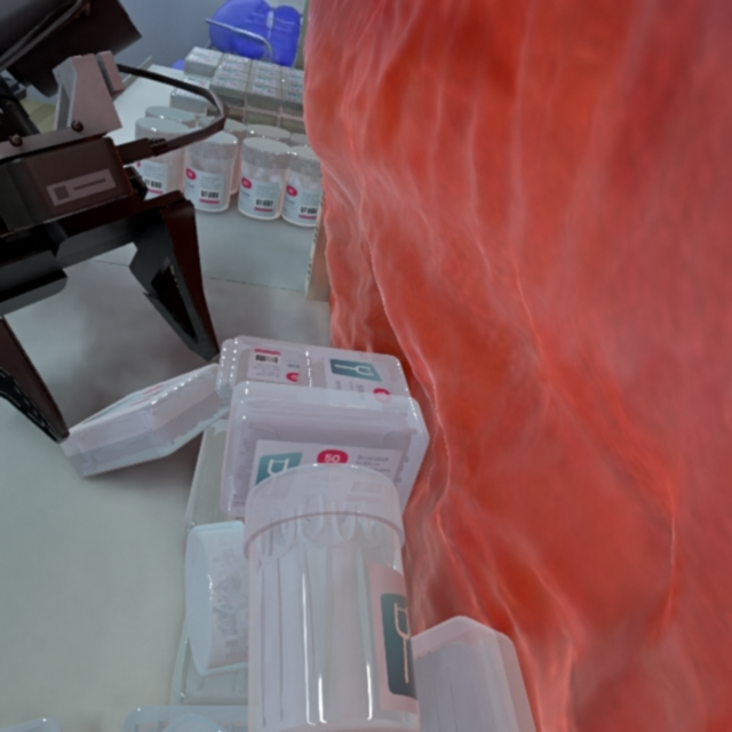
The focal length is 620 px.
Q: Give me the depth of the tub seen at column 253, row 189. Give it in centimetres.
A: about 67.1 centimetres
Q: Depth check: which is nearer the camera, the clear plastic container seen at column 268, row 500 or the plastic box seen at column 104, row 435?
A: the clear plastic container
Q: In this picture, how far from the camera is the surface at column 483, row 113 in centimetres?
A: about 13.4 centimetres
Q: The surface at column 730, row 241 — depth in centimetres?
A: about 6.5 centimetres
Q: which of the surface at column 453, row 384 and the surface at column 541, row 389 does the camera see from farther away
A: the surface at column 453, row 384
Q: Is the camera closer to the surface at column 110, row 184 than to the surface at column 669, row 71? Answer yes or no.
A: no
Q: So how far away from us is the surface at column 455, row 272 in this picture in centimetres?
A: about 19.6 centimetres
